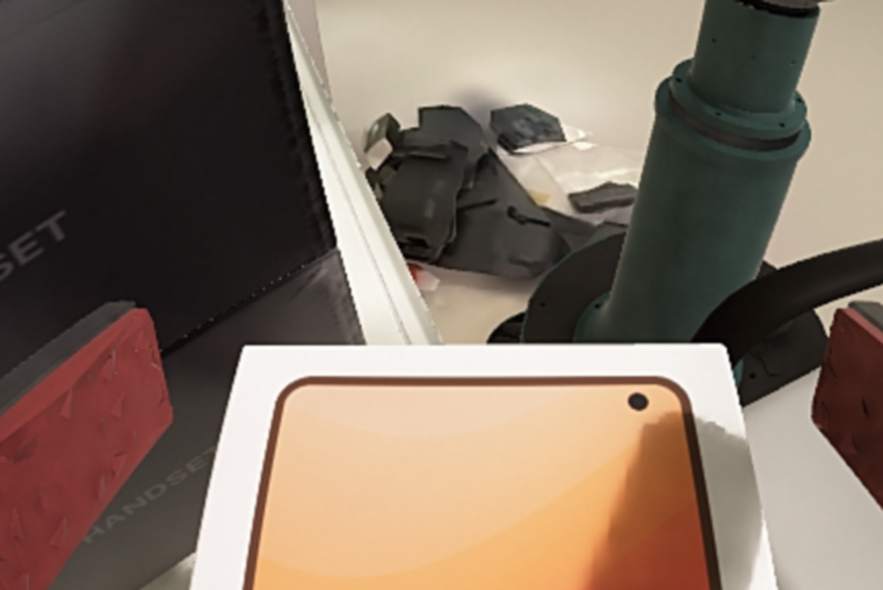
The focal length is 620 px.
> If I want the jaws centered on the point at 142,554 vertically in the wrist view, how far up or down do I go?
down by 4.4in
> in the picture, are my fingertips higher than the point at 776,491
yes
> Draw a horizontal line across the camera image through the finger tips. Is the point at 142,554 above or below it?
below
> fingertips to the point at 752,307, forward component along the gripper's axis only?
approx. 14.4in
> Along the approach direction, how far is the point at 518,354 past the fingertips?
approx. 0.8in
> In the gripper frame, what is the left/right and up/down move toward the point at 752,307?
right by 7.8in, down by 5.3in
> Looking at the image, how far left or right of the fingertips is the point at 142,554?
left by 5.0in
